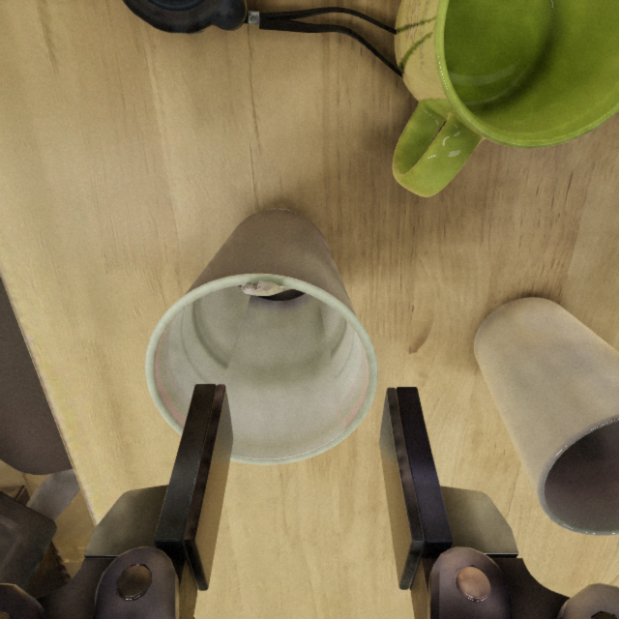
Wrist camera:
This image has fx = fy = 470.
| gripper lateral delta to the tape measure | 0.068m left |
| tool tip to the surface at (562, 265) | 0.264m |
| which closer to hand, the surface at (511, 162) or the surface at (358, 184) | the surface at (358, 184) |
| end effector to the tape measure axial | 0.176m |
